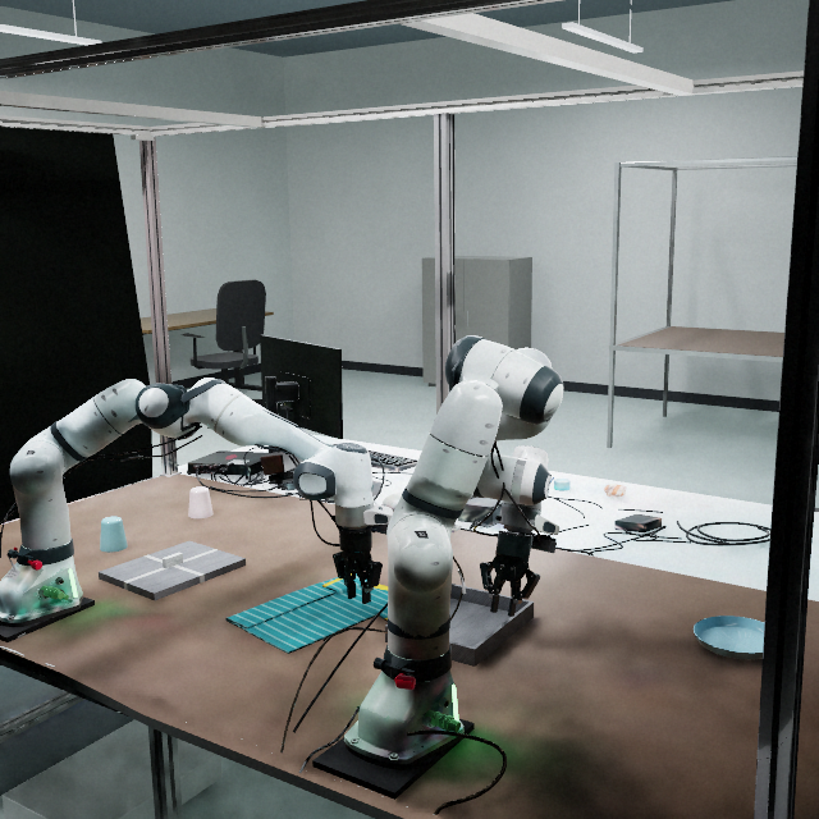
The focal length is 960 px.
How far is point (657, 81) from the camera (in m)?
2.020
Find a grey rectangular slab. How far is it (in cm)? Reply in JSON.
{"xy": [168, 562], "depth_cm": 251.0}
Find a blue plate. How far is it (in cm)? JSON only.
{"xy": [750, 632], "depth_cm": 212.6}
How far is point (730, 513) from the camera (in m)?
2.966
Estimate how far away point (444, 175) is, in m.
2.618
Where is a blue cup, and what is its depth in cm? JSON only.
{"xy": [113, 526], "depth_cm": 268.7}
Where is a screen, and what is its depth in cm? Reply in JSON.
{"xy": [283, 364], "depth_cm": 364.8}
